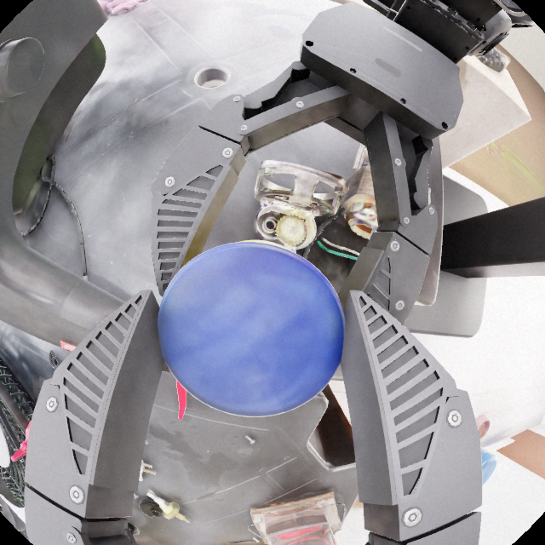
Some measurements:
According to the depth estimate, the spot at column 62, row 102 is 0.183 m from the camera.
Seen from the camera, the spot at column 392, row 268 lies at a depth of 0.103 m.
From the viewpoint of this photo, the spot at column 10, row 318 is 0.136 m away.
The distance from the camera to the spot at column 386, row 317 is 0.071 m.
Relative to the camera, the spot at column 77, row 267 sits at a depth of 0.228 m.
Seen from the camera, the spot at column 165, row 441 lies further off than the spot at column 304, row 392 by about 0.140 m.
